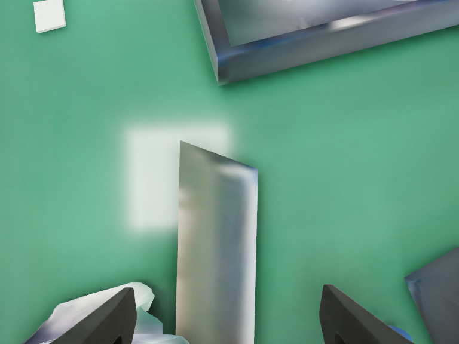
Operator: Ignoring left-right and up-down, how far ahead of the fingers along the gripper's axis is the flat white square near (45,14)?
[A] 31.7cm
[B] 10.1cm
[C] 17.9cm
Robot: B
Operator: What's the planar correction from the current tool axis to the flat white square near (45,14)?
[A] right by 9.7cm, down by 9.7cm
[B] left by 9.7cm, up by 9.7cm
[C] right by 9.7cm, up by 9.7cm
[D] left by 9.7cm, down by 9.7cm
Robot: B
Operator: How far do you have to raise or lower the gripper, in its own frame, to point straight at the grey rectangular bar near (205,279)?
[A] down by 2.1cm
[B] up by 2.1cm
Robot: A
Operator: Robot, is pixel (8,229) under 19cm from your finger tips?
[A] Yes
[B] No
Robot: A
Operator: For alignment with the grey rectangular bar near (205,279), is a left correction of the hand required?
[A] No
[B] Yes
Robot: B
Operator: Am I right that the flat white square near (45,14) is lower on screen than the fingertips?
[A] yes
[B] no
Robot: B
